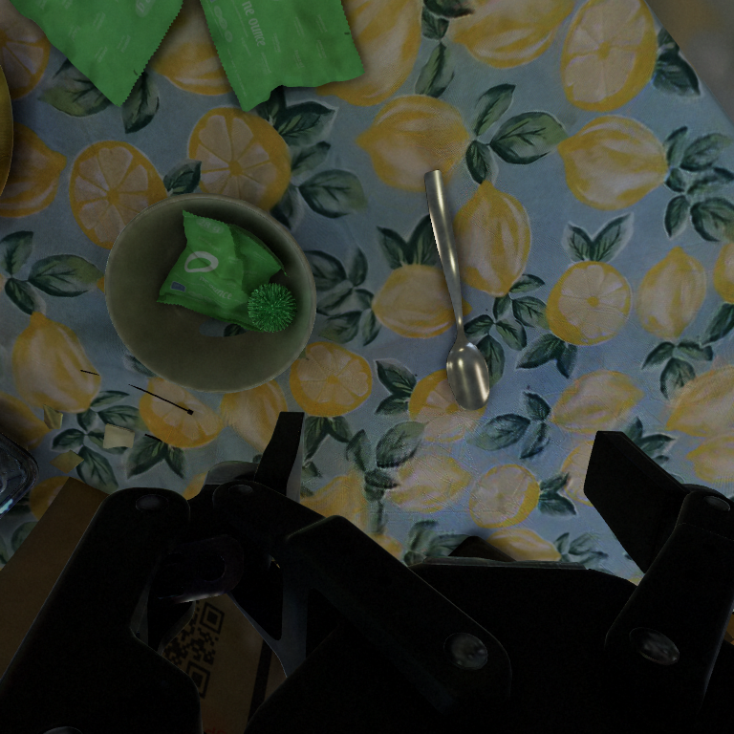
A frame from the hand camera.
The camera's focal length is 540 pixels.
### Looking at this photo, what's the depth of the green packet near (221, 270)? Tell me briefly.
The green packet near (221, 270) sits about 400 mm away.

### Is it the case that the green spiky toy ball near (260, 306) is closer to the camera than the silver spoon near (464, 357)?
yes

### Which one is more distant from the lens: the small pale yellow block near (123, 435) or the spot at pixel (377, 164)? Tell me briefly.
The small pale yellow block near (123, 435) is more distant.

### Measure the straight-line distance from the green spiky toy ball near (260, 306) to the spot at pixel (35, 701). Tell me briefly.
Best guess: 363 mm.

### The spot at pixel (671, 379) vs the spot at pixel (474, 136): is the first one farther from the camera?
yes

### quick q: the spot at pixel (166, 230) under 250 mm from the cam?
no

